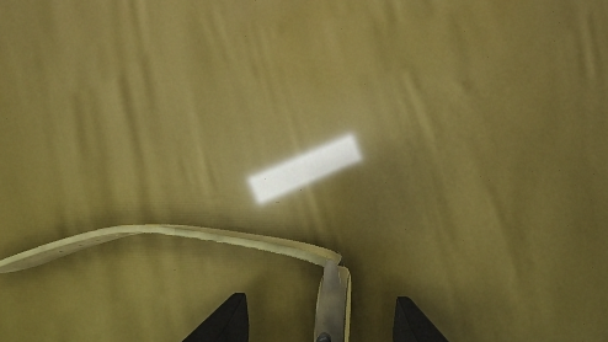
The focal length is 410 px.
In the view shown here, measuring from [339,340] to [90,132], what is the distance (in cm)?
10.5

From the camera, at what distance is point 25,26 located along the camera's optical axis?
0.14 m

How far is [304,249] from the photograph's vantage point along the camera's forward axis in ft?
0.38

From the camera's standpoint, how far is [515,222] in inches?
5.09

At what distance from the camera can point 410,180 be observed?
0.13 meters

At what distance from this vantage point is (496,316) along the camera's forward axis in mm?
129

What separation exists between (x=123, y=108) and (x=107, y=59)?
0.02 meters

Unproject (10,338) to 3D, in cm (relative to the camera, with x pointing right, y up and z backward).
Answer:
(-9.8, -5.6, -14.2)

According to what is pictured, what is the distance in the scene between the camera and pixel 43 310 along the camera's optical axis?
14.1 cm

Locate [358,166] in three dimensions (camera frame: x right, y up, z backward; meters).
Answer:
(0.018, 0.001, -0.134)

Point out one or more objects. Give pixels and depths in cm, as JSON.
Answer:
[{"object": "beige watch", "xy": [335, 318], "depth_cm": 10.3}]

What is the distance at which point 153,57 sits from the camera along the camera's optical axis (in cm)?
13.9

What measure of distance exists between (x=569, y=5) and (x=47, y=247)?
0.18 m

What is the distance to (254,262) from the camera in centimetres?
13.6

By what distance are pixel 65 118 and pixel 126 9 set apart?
0.04 metres
